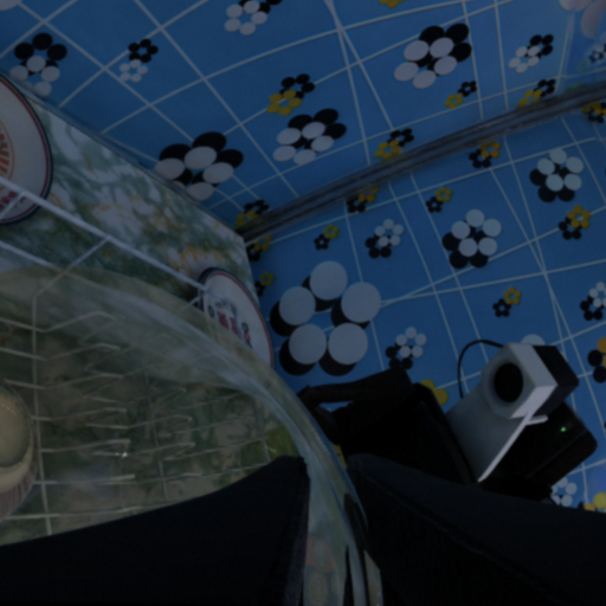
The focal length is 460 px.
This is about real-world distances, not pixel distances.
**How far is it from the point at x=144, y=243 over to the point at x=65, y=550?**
Roughly 23.9 in.

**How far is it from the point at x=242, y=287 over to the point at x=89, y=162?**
Roughly 12.7 in.

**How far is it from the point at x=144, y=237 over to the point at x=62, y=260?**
Roughly 6.7 in.

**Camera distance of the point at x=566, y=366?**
Roughly 8.8 in.

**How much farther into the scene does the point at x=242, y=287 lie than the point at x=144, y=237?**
Roughly 6.3 in.

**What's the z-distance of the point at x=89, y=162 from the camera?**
Roughly 20.5 in.

